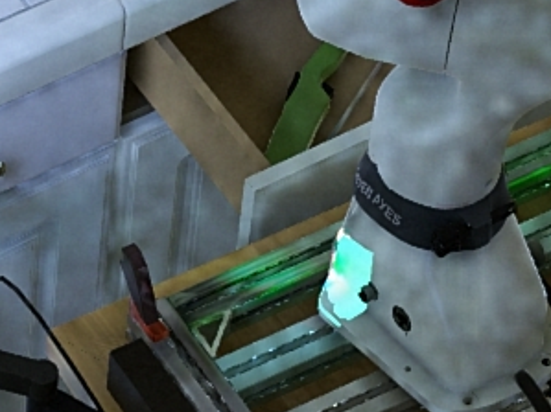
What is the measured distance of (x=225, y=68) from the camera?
4.48 m

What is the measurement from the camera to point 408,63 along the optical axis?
389.8cm

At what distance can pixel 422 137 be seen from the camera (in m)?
3.96

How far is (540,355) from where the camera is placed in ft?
13.54

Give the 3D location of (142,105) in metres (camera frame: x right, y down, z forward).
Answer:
(-0.119, -0.090, 4.475)

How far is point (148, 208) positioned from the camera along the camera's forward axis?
4.56m

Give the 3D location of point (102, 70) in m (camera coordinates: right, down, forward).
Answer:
(-0.152, -0.119, 4.352)

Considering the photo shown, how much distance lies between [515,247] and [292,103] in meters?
0.41

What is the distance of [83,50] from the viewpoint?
4293 mm

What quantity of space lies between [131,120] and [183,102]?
0.10 m

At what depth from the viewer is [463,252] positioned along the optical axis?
4.05 meters

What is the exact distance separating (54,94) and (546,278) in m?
0.46

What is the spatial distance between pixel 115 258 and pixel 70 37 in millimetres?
387

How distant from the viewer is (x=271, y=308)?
4174 mm

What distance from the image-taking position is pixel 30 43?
425.2 centimetres

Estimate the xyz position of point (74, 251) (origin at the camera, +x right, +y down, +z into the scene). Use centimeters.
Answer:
(-18.4, 4.1, 454.3)
